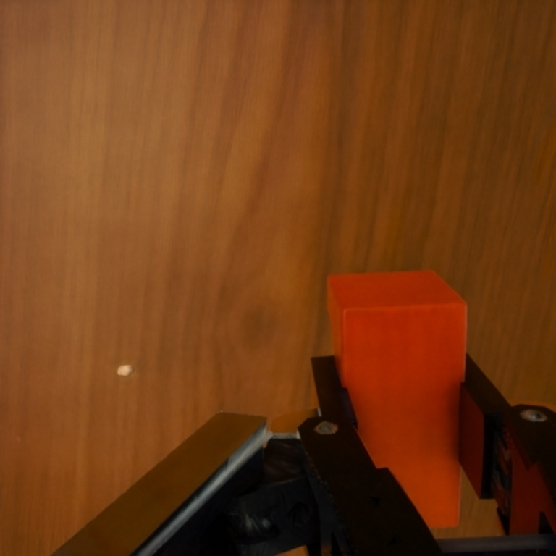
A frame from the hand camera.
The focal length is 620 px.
camera-to-point x=460, y=99 distance: 8 in.
point x=510, y=231 distance from lens: 8 in.
point x=337, y=497-point x=198, y=339 closer to camera: Point x=337, y=497.
